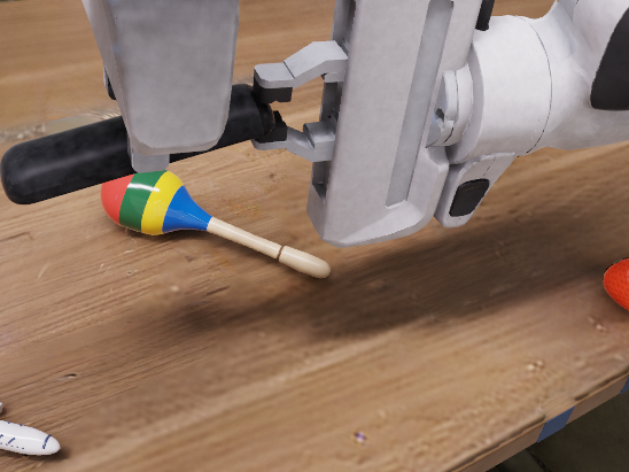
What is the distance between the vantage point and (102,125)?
1.439ft

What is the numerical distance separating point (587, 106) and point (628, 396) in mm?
1008

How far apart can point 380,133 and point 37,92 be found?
46.5 centimetres

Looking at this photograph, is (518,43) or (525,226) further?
(525,226)

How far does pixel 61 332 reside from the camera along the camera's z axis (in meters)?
0.588

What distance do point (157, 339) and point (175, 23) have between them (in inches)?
12.95

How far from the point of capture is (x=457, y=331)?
63.5cm

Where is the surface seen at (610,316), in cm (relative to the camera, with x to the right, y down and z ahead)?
(24.5, 6.7, 66.9)

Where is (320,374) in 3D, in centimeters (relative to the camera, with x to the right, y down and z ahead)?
(0.5, 9.9, 58.5)

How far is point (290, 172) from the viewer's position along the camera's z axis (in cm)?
76.8

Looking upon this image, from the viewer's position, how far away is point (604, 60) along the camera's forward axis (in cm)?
44.7

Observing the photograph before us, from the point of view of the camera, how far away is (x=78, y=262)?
2.113ft

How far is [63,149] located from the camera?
42.6 centimetres

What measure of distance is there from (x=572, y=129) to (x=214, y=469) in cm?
30.7

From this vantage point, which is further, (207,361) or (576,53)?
(207,361)

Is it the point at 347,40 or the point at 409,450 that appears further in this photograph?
the point at 409,450

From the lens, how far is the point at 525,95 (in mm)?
469
